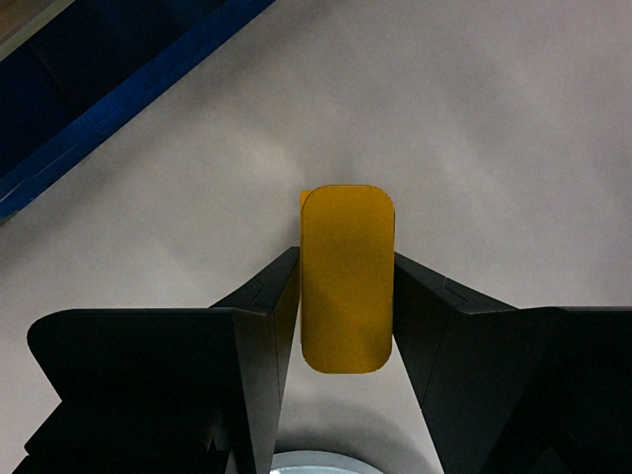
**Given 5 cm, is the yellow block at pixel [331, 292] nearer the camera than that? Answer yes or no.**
No.

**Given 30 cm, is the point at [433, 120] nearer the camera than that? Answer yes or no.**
Yes.

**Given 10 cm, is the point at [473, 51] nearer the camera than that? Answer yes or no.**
No.

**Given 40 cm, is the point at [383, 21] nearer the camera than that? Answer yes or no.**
Yes.

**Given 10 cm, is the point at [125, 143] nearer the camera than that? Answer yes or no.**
No.

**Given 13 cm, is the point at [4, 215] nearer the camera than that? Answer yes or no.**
No.

